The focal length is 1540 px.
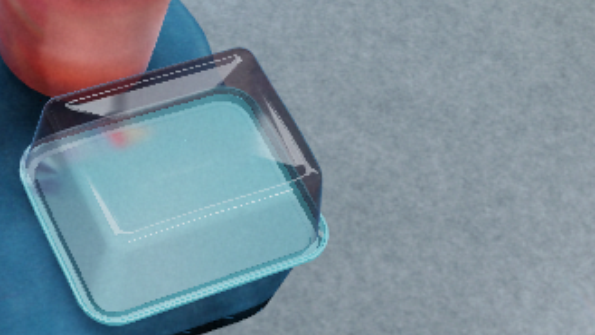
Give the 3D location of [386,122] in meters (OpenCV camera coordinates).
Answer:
(0.107, -0.055, 1.872)

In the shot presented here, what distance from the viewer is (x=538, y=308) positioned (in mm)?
1757

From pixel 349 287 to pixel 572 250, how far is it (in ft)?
0.92

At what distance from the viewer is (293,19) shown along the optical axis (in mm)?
1939

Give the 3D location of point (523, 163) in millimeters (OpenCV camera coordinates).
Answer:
(274, -4, 1877)

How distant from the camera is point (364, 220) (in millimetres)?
1780

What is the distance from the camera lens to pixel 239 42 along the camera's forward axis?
1.90 meters

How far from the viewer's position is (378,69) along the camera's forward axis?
1918mm

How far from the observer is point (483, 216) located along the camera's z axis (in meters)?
1.82

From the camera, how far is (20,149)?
82.2 cm

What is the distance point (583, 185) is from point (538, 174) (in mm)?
57

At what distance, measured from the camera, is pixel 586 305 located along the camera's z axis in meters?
1.77

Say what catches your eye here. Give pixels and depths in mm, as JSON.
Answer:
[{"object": "clear teal container", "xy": [131, 176], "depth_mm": 754}]
